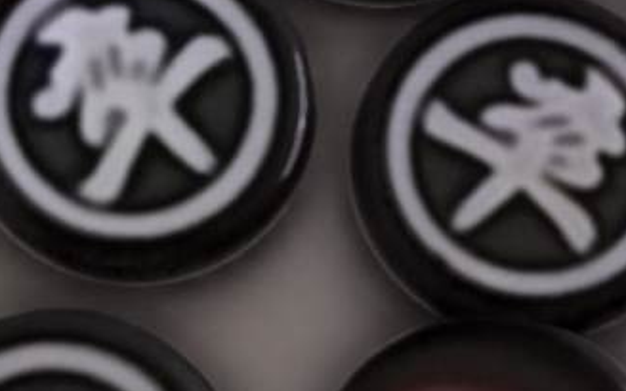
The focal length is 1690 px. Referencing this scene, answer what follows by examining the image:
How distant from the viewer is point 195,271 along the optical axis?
206 millimetres

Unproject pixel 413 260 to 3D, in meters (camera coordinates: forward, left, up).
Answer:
(0.205, -0.012, -0.008)

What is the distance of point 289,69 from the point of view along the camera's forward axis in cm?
20.9

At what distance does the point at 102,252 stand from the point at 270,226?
2.1 cm

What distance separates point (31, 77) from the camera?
20.7 cm

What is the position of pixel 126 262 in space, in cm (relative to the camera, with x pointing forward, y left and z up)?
(20.2, 2.2, -0.8)

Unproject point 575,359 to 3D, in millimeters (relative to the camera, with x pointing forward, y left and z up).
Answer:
(202, -31, -20)

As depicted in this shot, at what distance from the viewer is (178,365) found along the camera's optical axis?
0.20 m

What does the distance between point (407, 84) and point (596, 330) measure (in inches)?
1.50

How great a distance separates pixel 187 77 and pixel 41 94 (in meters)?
0.02

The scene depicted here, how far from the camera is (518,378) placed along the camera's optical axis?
20.1cm

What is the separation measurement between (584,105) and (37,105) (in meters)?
0.07

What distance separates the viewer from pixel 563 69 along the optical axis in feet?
0.70

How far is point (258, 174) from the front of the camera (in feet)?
0.67

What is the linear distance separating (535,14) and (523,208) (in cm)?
2.5

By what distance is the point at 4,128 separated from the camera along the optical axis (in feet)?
0.67

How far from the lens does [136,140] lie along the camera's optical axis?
205mm
